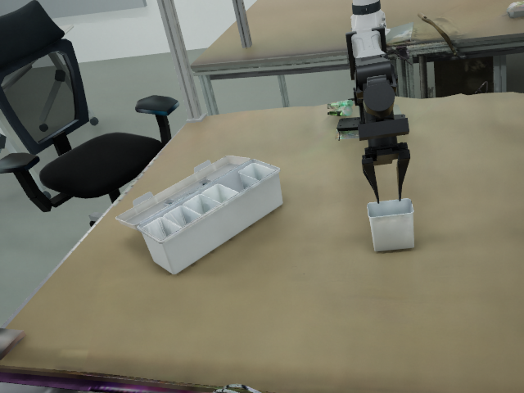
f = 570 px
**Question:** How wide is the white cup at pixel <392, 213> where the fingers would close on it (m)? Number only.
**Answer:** 0.08

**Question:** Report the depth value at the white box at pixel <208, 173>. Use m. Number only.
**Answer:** 1.51

